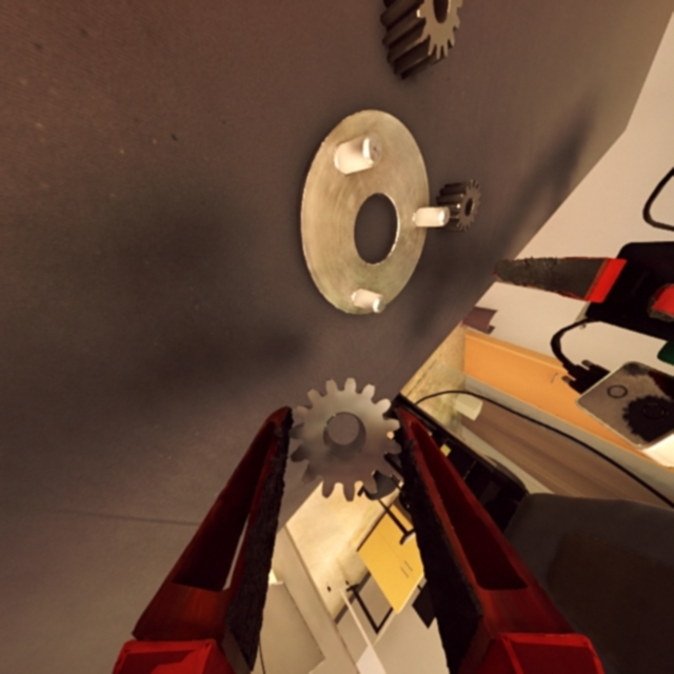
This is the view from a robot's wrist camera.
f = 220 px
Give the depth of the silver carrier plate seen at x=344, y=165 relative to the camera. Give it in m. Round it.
The camera is 0.13 m from the silver carrier plate seen at x=344, y=165.
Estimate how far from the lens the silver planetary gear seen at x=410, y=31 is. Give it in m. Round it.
It's 0.12 m away.
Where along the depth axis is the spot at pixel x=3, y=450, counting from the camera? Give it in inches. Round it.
4 in or so.
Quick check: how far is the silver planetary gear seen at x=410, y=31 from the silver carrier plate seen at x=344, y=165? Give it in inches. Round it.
~3 in
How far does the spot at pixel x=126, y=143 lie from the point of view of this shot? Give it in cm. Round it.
It's roughly 9 cm from the lens.
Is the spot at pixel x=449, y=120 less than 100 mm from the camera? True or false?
false
